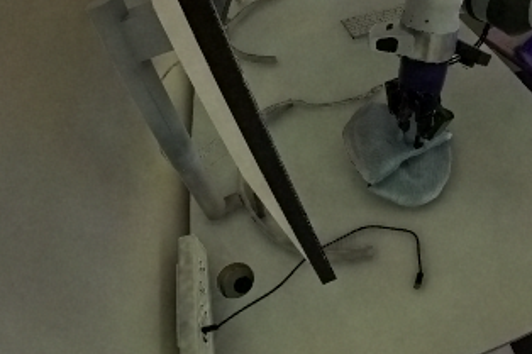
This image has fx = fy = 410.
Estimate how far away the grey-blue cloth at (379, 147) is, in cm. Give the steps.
True size ≈ 20.4 cm
Edge pixels: (342, 132), (448, 176)
Size in the image = √((448 - 342)² + (176 - 132)²) = 115 px
Distance = focal length · true size / size in the image = 410 · 20.4 / 115 = 72.7 cm
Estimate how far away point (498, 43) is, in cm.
124.6
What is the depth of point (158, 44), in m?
0.466
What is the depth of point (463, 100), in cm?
80.8
